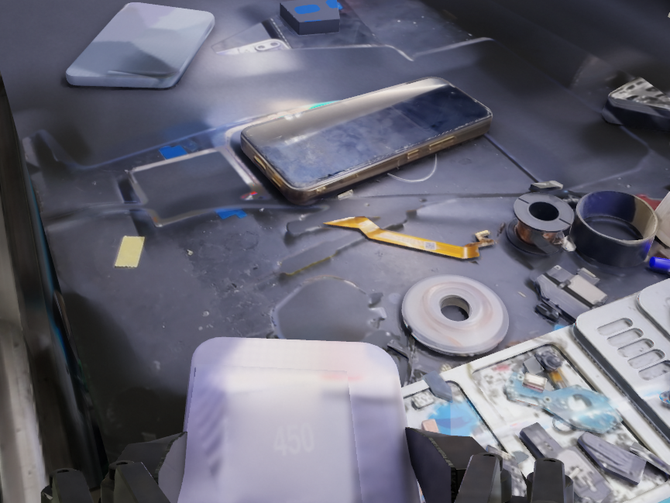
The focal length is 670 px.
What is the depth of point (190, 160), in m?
0.444
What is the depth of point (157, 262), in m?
0.376
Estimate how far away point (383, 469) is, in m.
0.213
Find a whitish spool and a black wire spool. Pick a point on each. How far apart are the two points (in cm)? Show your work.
Whitish spool: pixel (482, 321), depth ≈ 33.4 cm
Black wire spool: pixel (538, 224), depth ≈ 36.5 cm
Difference across the image ≈ 6.4 cm
Depth difference = 36.5 − 33.4 = 3.1 cm
Distance = √(difference across the image² + depth difference²) = √(6.4² + 3.1²) = 7.1 cm
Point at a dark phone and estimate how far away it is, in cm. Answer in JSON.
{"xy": [362, 144], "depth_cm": 43.1}
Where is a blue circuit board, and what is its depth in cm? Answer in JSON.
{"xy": [576, 406], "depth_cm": 29.6}
